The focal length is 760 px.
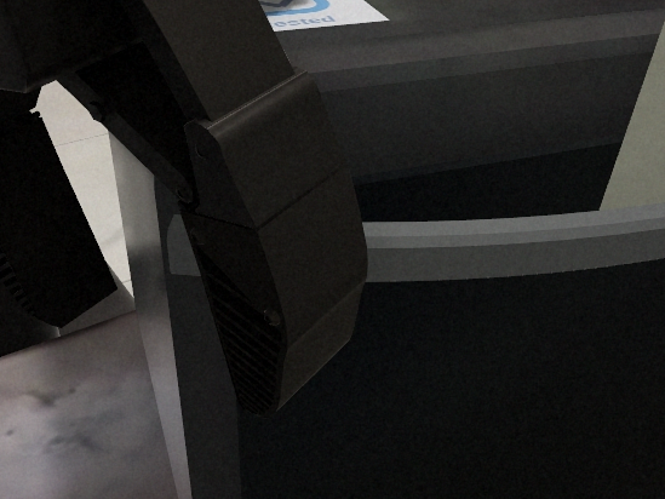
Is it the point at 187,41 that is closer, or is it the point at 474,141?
the point at 187,41

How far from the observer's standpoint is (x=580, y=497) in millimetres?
337

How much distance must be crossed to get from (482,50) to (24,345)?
531 millimetres

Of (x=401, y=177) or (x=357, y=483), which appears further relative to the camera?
(x=357, y=483)

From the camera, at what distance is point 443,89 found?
0.198 m

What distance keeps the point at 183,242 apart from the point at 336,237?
0.046 m

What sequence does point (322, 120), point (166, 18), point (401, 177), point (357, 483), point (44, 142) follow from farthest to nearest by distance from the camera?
point (357, 483) > point (44, 142) > point (401, 177) > point (322, 120) > point (166, 18)

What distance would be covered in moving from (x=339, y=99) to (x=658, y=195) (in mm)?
107

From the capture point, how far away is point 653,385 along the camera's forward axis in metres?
0.303

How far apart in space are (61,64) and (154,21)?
0.81 inches

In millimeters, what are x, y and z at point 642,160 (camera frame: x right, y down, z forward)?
(90, -26, 219)

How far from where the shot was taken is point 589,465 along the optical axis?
1.060ft

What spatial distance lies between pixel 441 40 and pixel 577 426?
0.564 ft

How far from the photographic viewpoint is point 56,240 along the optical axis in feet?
0.750

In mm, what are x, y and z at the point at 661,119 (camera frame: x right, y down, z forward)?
(92, -37, 212)

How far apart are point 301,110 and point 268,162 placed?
0.013 metres

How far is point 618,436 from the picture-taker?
1.041 ft

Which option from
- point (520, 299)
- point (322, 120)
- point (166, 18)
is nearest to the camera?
point (166, 18)

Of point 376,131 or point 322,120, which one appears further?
point 376,131

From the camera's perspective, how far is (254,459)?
244 mm

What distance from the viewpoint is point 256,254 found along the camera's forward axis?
0.140 meters

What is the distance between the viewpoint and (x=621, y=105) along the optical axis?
22.3 cm

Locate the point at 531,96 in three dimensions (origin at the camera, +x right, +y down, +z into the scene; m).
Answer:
(0.055, -0.042, 0.209)
